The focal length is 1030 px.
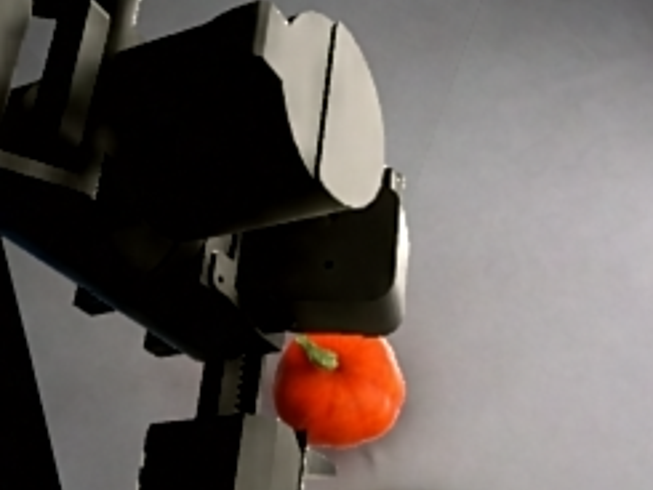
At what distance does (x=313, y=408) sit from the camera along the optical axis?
23.32 inches

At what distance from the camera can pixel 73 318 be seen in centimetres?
68.1

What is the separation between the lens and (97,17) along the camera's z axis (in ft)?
0.997

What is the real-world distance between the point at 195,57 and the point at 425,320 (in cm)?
42.2

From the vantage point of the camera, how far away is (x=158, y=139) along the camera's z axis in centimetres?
29.4

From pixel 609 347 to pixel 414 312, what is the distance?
0.130 metres

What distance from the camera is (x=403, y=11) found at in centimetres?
81.3

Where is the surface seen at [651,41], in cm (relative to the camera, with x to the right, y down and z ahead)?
(25.0, -15.5, 79.8)

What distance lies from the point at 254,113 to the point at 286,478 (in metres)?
0.152

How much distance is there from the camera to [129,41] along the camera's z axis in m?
0.309

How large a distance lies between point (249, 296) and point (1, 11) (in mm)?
125

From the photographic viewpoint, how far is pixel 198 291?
1.169 ft

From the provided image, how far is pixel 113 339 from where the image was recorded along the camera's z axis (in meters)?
0.673

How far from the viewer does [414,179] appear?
0.735 meters

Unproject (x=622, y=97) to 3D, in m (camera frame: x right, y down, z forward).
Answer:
(0.221, -0.109, 0.771)

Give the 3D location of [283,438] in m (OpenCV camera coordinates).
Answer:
(-0.016, 0.072, 0.375)
